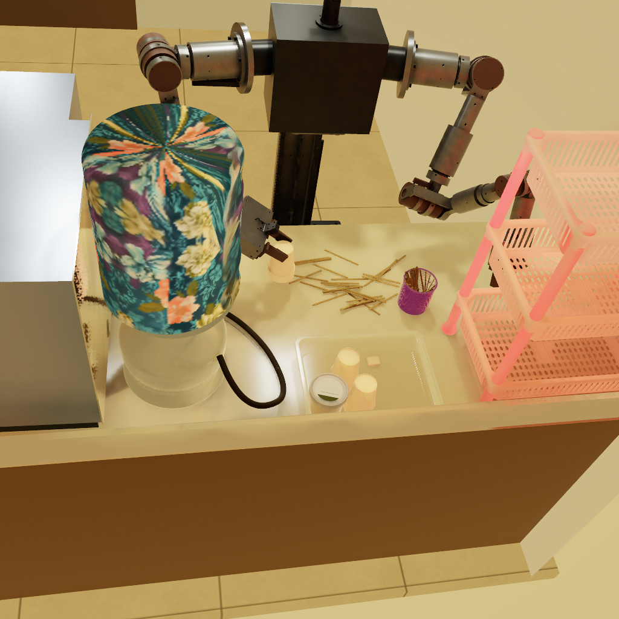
Along the viewing direction, how far away is the black hose at (252, 404)? Tell me briefly. Answer: Close to 1.55 m.
how far away is the purple mesh cup at (420, 305) from the camera in this shot
Tell me briefly. Answer: 1.86 m, roughly.
Need depth of point (436, 534) from the camera. Answer in a sentence. Answer: It's about 2.26 m away.
Less than 0.6 m between the lens and the floral patterned cylinder at (161, 234)? (yes/no) Answer: no
What's the depth of the pink plastic basket rack at (564, 320) in this frame? Tell me briefly. Answer: 1.42 m or so.
Which is nearer to the camera, would you say: point (604, 302) or point (181, 537)? Tell me briefly. Answer: Closer: point (604, 302)
how far apart the black hose at (252, 404) and the purple mesh cup at (420, 305)
Tell me briefly. Answer: 0.56 m or so.
Does point (487, 230) or point (120, 527) sit farther from the camera? Tell me briefly. Answer: Farther: point (120, 527)
